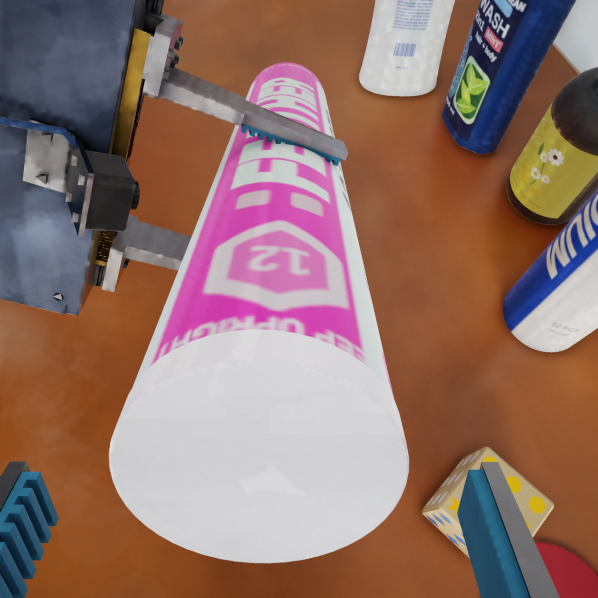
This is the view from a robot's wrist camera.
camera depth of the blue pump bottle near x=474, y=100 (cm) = 47.9
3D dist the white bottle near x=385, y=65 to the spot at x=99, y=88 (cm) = 39.7
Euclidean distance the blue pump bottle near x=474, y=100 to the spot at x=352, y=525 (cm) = 44.5
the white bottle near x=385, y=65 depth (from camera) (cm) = 53.0
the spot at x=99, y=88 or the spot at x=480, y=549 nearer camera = spot at x=480, y=549
